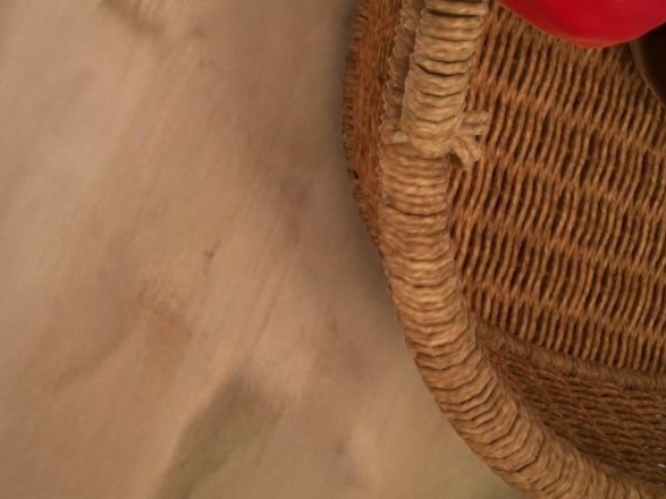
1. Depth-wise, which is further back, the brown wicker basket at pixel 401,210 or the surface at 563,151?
the surface at 563,151
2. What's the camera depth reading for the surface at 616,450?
585 millimeters
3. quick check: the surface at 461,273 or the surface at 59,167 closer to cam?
the surface at 59,167
